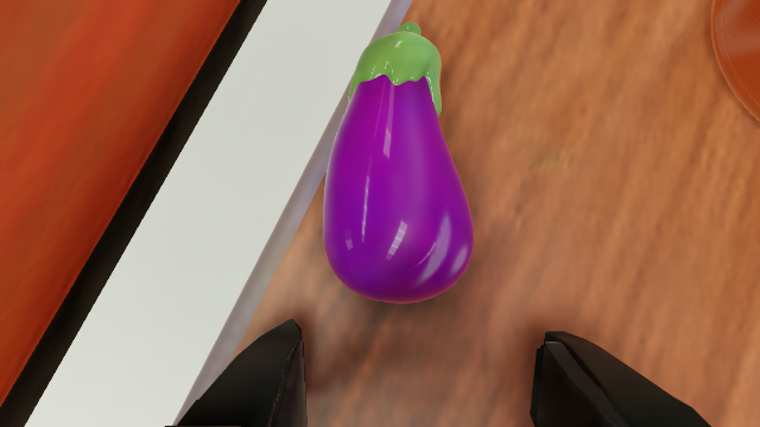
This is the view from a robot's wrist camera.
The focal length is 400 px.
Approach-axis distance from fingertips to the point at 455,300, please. Around 0.6in.
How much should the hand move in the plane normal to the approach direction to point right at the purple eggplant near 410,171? 0.1in to the left, 1.9in up.
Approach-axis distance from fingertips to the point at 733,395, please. Around 0.3in.
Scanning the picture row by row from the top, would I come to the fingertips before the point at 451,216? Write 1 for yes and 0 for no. 0.
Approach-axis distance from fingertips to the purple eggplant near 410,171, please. Around 0.3in.
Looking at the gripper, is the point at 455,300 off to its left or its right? Right.
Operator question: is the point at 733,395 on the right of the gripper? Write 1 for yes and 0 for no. 1
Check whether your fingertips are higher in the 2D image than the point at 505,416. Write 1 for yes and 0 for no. 1.
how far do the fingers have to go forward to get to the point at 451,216 Around 0.2in.
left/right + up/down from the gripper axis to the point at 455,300 0.5in to the right, 0.4in up.
